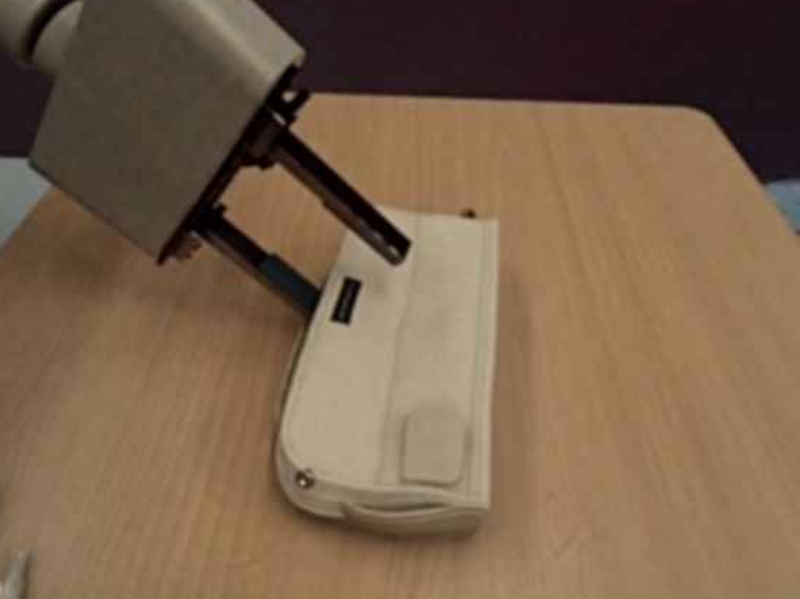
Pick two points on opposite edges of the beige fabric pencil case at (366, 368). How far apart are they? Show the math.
Actual span ≈ 11.8 cm
Endpoints: (287, 366), (493, 373)
Apparent span = √((493 − 287)² + (373 − 366)²) = 206 px
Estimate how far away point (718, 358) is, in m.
0.361
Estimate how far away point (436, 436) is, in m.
0.274
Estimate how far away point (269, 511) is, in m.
0.293
